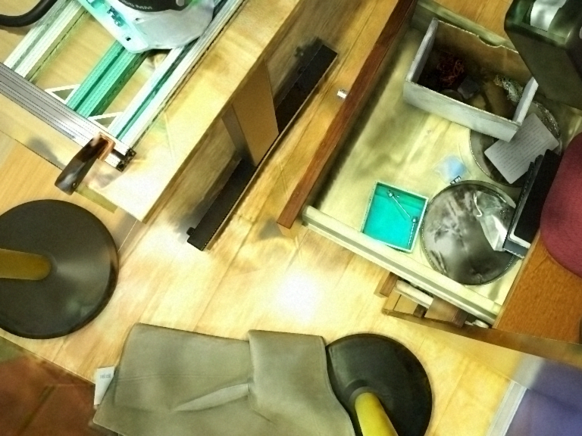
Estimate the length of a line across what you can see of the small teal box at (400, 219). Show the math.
Actual size ~ 6.8 cm
Endpoints: (367, 209), (419, 225)
Apparent size = sqrt((419 - 367)**2 + (225 - 209)**2) = 54 px
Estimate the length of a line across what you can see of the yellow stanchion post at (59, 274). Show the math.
Actual size ~ 35.1 cm
Endpoints: (59, 199), (59, 337)
Apparent size = 337 - 199 = 138 px
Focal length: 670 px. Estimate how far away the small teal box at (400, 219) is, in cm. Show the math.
Depth = focal length * actual size / apparent size = 670 * 6.8 / 54 = 84.4 cm
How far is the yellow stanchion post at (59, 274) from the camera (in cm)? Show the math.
Depth = focal length * actual size / apparent size = 670 * 35.1 / 138 = 170.4 cm
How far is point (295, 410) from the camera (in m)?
1.57
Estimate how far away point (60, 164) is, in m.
1.03
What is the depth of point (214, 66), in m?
1.07
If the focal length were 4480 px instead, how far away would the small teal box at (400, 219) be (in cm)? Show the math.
Depth = focal length * actual size / apparent size = 4480 * 6.8 / 54 = 564.1 cm
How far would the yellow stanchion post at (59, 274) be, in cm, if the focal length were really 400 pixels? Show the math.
Depth = focal length * actual size / apparent size = 400 * 35.1 / 138 = 101.7 cm
